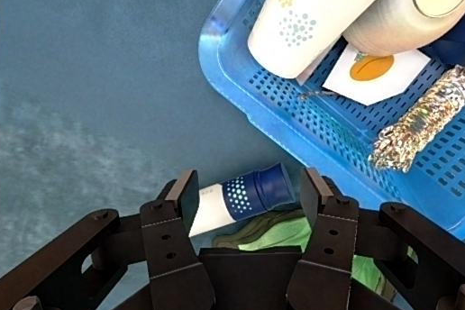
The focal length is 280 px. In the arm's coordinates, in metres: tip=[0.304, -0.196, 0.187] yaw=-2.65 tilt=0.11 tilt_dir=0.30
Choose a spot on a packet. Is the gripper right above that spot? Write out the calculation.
Packet: at (375, 82)
Where the gripper would land: (265, 123)
Gap right in the image: about 0.114 m
Gap up in the image: about 0.046 m
Image right, in the arm's axes = (cos(yaw), sin(yaw)) = (cos(-2.65), sin(-2.65)) = (-0.882, -0.472)
Image up, in the arm's axes = (-sin(yaw), cos(yaw)) = (0.472, -0.882)
Move = gap right * image right + gap up * image up = 0.114 * (-0.882, -0.472) + 0.046 * (0.472, -0.882) = (-0.079, -0.094) m
Goal = tip + move = (0.304, -0.196) + (-0.079, -0.094) = (0.225, -0.290) m
Distance to move = sqrt((-0.079)^2 + (-0.094)^2) = 0.123 m
Lined up (within 0.02 m)? 0.123 >= 0.02, so no
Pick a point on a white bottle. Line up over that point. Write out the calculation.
White bottle: at (218, 200)
Where the gripper would land: (265, 123)
Gap right in the image: about -0.050 m
Gap up in the image: about -0.076 m
Image right, in the arm's axes = (cos(yaw), sin(yaw)) = (cos(-2.65), sin(-2.65)) = (-0.882, -0.472)
Image up, in the arm's axes = (-sin(yaw), cos(yaw)) = (0.472, -0.882)
Move = gap right * image right + gap up * image up = -0.050 * (-0.882, -0.472) + (-0.076) * (0.472, -0.882) = (0.008, 0.091) m
Goal = tip + move = (0.304, -0.196) + (0.008, 0.091) = (0.312, -0.105) m
Distance to move = sqrt(0.008^2 + 0.091^2) = 0.091 m
Already lined up (within 0.02 m)? 0.091 >= 0.02, so no
